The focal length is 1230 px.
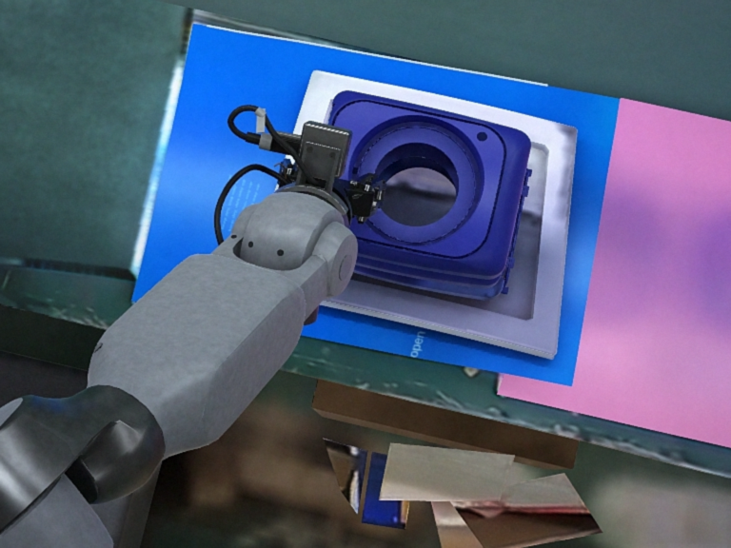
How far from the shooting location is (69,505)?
2.393 ft

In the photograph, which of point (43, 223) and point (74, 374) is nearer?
point (43, 223)

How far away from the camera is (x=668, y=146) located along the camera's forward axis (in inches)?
56.45

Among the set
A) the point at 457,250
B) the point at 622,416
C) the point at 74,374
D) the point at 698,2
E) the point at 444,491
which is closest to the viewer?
the point at 457,250

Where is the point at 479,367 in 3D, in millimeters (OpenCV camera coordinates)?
(129, 106, 1396)

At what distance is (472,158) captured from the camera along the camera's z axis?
1298 millimetres

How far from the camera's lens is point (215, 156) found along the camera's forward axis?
1440 millimetres

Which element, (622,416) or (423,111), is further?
(622,416)

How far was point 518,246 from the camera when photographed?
140.2 centimetres

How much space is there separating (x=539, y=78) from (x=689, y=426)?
1.454ft

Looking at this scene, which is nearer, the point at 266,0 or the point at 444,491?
the point at 266,0

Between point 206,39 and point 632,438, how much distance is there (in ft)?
2.22

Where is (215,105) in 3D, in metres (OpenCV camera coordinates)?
(-0.176, -0.199, 1.450)

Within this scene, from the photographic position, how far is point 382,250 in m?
1.27

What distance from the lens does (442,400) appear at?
1393mm

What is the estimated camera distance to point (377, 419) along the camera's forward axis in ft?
6.03

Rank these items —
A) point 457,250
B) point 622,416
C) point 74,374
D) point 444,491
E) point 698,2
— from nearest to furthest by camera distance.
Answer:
1. point 457,250
2. point 622,416
3. point 698,2
4. point 444,491
5. point 74,374

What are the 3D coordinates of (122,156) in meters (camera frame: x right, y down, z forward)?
(-0.285, -0.138, 1.444)

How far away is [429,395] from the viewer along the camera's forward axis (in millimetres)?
1395

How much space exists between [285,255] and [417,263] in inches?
12.90

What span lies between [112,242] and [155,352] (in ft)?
2.02

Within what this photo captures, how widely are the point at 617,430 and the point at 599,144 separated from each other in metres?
0.33

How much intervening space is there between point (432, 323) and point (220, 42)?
1.387ft
